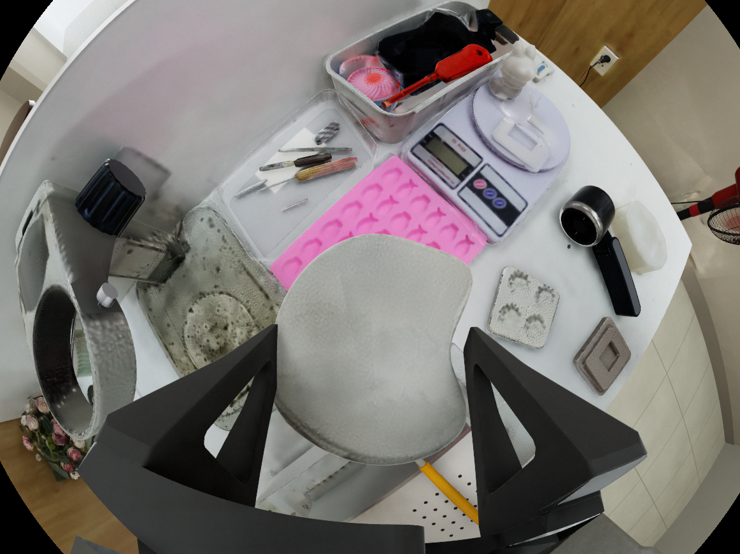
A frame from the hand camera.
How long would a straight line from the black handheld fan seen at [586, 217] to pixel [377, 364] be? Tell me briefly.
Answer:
approx 11.4 in
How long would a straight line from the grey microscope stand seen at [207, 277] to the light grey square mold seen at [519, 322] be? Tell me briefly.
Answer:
approx 13.6 in
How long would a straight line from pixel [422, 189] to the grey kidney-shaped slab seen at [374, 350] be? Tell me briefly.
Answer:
approx 9.3 in
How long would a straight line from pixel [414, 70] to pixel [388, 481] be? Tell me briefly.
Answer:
approx 15.4 in
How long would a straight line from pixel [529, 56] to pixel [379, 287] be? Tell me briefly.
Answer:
approx 12.5 in
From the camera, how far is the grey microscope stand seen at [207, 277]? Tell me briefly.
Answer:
11.4 in.
